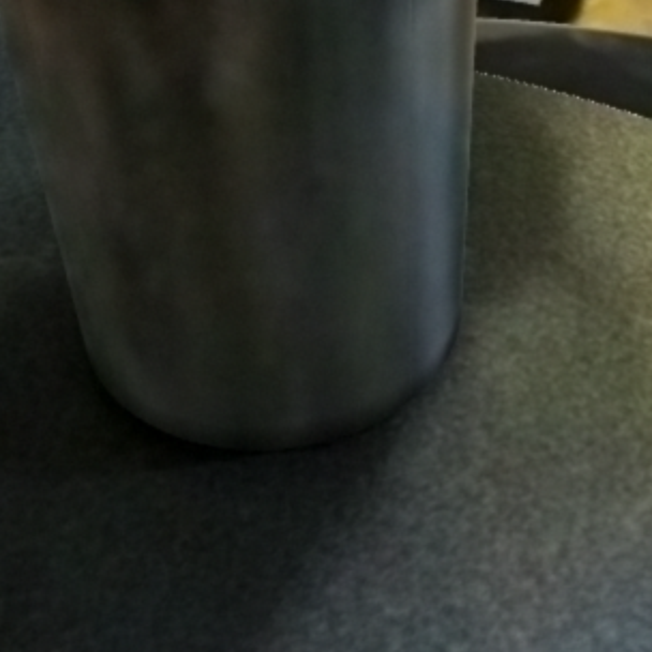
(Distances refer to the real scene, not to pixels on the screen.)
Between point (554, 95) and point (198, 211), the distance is 9.1 in.
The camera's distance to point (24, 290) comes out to 16.1 in.
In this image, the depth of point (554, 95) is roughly 18.7 in.
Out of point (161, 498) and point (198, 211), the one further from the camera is point (161, 498).
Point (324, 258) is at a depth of 12.0 in.
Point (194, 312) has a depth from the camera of 12.5 in.
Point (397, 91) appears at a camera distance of 11.1 in.
